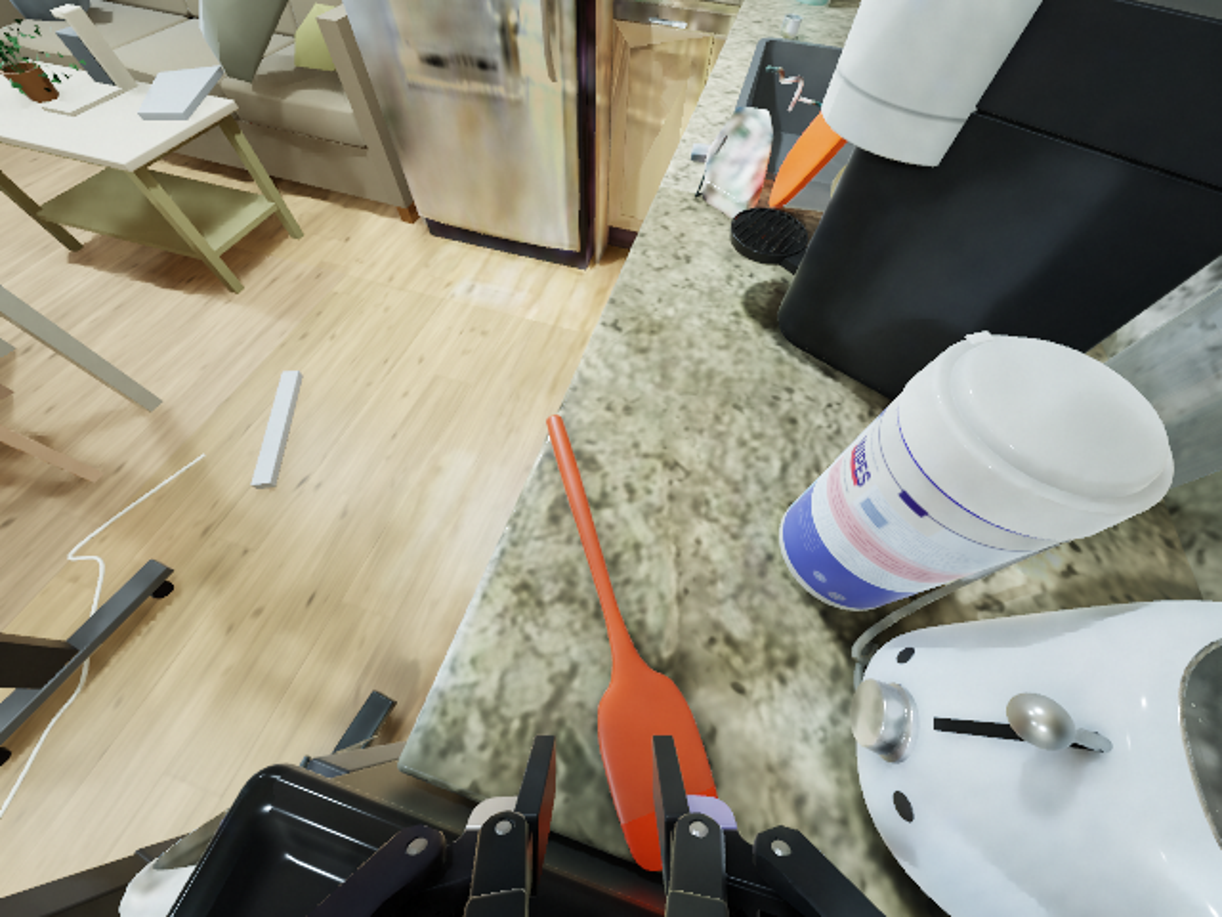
Please work out how wide the wipes canister located at x=969, y=480 is. In centimeters, please. A rough figure will do. Use a full sentence.
Answer:
The real-world width of the wipes canister located at x=969, y=480 is close to 11 cm.
Depth check: which is nearer the camera, the red utensil located at x=648, y=694 or the wipes canister located at x=969, y=480? Use a full sentence.
Answer:
Looking at the red utensil located at x=648, y=694 and the wipes canister located at x=969, y=480, what sits nearer the lens is the wipes canister.
